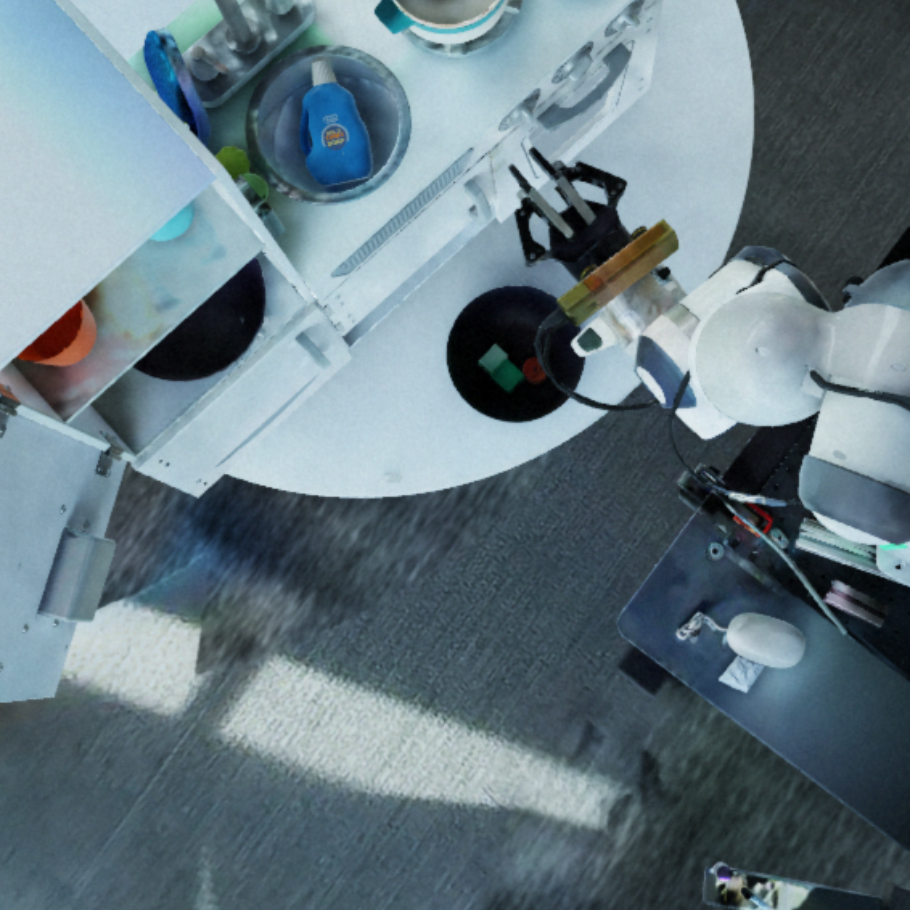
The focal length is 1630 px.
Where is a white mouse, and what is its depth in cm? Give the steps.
Location: (775, 650)
Opposite edges: (693, 617), (803, 652)
Size in the image = √((803 - 693)² + (652 - 617)²) = 115 px
Real size ≈ 12.9 cm
Distance = focal length · real size / size in the image = 1630 · 12.9 / 115 = 182.8 cm
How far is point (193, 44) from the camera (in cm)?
164.8
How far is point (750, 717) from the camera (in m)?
1.834
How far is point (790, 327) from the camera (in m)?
1.233
